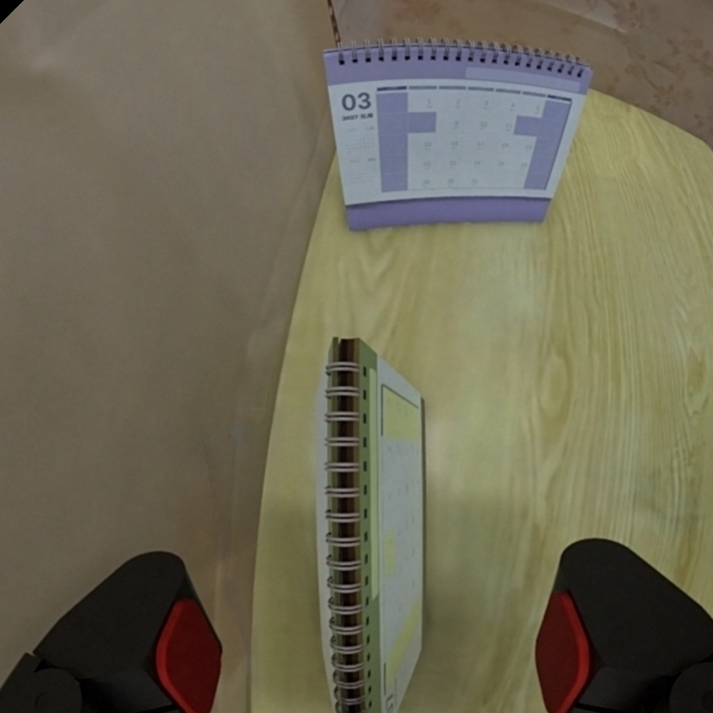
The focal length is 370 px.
### Out of the surface at (354, 452) and the purple desk calendar seen at (512, 119), which is closer in? Answer in JSON.
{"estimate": "surface at (354, 452)"}

### Which is closer to the camera if you compare the surface at (691, 266) and the surface at (610, 499)? Answer in JSON.
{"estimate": "surface at (610, 499)"}

### how far the surface at (610, 499) from the purple desk calendar seen at (512, 119)
Report lengths in mm. Answer in JSON.
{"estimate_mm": 323}

### What's the distance to the surface at (551, 512) from the camera position, in mm? Answer in JSON.
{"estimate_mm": 248}

### Let me check the distance from the surface at (418, 356) to the surface at (381, 296). Report lengths in mm. Answer in JSON.
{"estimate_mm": 61}

### quick q: the surface at (418, 356) under 600mm from the cam? Answer in JSON.
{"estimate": true}

### Range to the surface at (684, 192), in mm? Answer in JSON.
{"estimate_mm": 320}

### Please determine how far apart the surface at (551, 512) and the surface at (354, 452) are. Report lengths in mm. Answer in JSON.
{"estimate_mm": 225}

